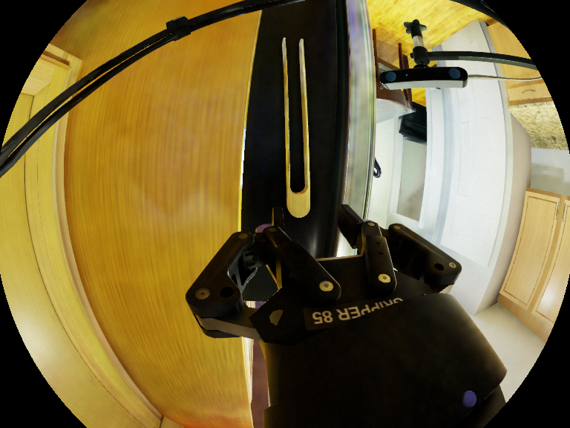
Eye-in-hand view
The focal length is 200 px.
the spot at pixel 363,56 distance from lens (millimeters): 208
the spot at pixel 128,178 distance from viewpoint (millimeters): 194
range to the spot at pixel 335,108 (millimeters): 222
camera range to the spot at pixel 333,226 (millimeters): 257
the spot at pixel 165,179 depth from viewpoint (millimeters): 200
the spot at pixel 281,168 depth (from camera) (millimeters): 230
